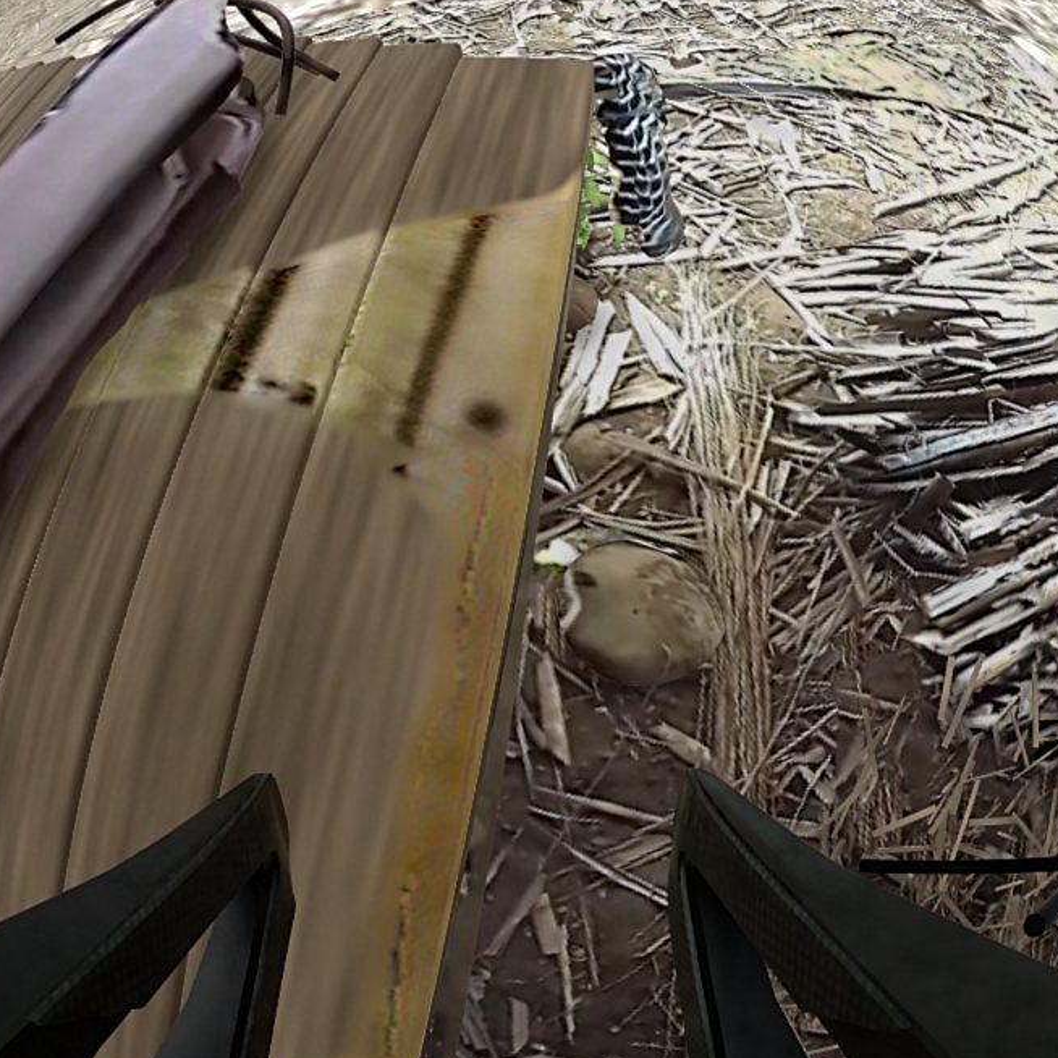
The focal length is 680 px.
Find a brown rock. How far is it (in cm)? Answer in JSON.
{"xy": [625, 623], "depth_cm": 67.7}
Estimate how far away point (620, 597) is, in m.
0.690
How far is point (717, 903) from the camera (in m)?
0.080
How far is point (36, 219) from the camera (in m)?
0.161
